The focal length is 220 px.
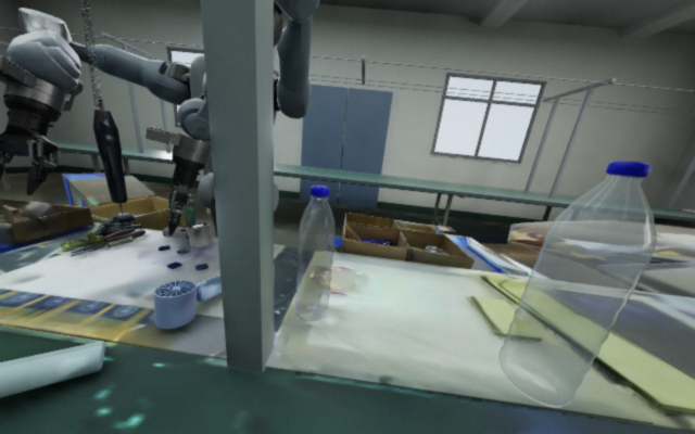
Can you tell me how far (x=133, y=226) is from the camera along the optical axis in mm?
678

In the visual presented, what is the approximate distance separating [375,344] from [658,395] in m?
0.404

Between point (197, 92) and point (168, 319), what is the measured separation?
0.695 metres

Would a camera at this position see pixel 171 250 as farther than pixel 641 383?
Yes

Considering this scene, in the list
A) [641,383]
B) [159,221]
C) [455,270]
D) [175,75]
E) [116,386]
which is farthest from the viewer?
[159,221]

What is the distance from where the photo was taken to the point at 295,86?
2.179 feet

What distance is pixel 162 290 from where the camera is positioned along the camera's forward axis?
0.347 metres

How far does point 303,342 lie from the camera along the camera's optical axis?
1.149 ft

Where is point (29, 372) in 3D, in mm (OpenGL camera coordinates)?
(-346, -170, -240)

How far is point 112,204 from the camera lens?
4.115ft

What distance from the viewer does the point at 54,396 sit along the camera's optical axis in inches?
9.91

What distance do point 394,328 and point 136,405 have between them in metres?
0.359

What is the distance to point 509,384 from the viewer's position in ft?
1.041

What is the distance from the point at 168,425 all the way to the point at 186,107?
0.579 m

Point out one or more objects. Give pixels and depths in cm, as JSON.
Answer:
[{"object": "pliers", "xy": [141, 232], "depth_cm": 63.4}, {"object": "large water bottle", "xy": [559, 344], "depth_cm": 26.6}, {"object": "black tapered cylinder", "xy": [118, 193], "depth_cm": 49.0}, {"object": "small water bottle", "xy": [314, 219], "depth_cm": 33.8}]

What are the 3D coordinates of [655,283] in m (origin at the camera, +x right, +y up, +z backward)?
(1.384, -0.300, -0.992)

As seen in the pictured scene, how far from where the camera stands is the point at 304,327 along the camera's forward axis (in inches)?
14.97

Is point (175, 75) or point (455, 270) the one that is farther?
point (175, 75)
